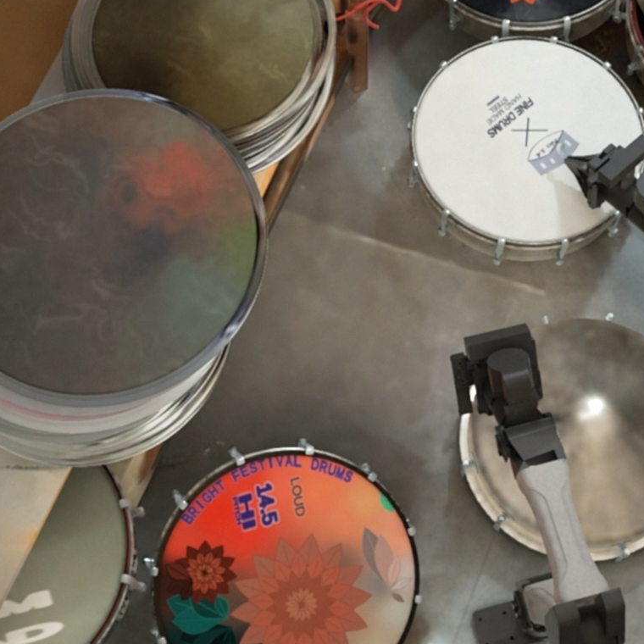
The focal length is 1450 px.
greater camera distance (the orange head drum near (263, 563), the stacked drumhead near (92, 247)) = the orange head drum
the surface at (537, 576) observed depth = 2.18 metres
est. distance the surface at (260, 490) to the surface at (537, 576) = 0.44 metres
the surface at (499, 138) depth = 2.37 metres
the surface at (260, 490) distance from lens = 2.14 metres
